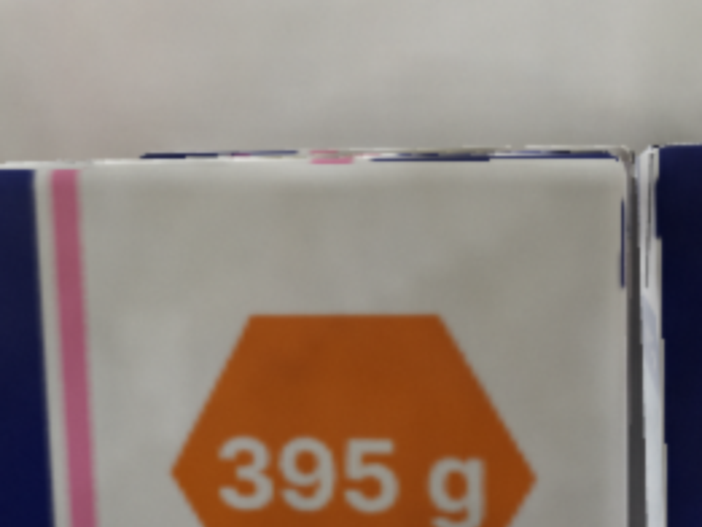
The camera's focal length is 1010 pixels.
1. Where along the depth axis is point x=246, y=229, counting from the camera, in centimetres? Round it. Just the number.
9
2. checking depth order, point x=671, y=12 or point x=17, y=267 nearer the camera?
point x=17, y=267
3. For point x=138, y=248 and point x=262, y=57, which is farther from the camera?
point x=262, y=57
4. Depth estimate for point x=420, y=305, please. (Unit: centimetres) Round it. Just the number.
8
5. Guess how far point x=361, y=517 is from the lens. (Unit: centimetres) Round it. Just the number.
9
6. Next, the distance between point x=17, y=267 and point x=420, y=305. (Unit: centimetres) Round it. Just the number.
4
